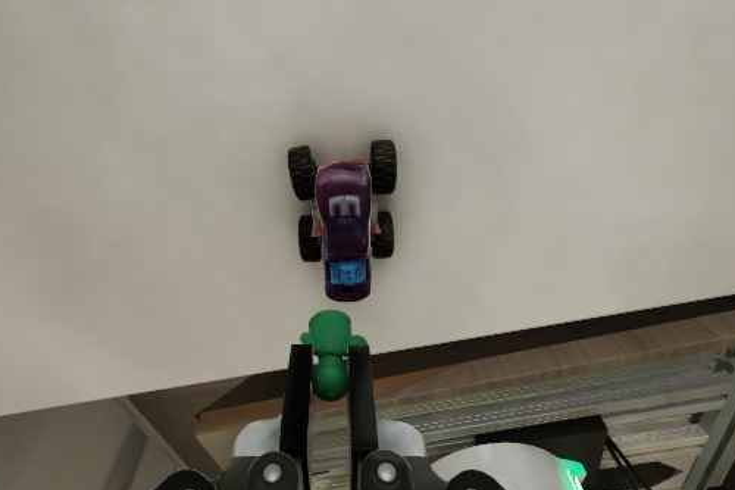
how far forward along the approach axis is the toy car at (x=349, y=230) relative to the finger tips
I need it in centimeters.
7 cm.

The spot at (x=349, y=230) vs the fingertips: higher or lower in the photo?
Higher.

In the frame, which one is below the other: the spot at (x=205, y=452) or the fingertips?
The spot at (x=205, y=452).

